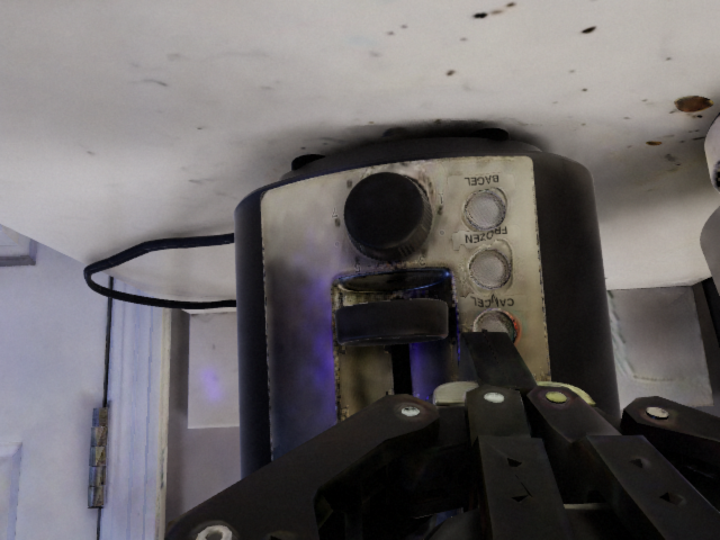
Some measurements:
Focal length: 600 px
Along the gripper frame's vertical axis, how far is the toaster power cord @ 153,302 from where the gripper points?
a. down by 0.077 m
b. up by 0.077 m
a
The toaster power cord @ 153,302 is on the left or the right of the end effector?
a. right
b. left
b
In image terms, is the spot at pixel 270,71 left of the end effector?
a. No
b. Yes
b
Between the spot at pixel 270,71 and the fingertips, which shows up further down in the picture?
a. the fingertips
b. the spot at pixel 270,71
a
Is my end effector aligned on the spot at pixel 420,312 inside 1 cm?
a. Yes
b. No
b
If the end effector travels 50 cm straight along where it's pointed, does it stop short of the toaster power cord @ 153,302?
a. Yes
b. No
b
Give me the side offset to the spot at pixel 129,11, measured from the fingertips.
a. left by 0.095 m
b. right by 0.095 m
a
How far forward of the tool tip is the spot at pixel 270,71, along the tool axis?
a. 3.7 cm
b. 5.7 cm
a
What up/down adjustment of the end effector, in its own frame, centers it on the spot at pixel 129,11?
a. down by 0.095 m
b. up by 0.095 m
b
